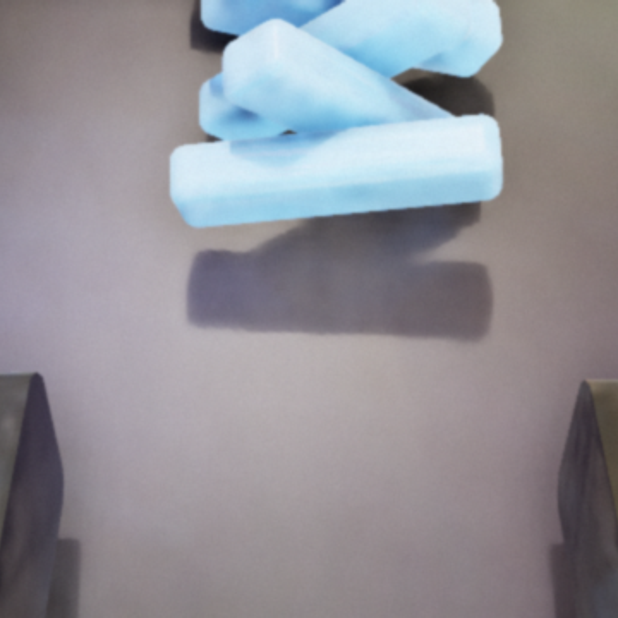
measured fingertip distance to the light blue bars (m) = 0.03
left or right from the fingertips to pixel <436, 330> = right
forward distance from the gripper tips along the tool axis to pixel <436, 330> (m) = 0.02
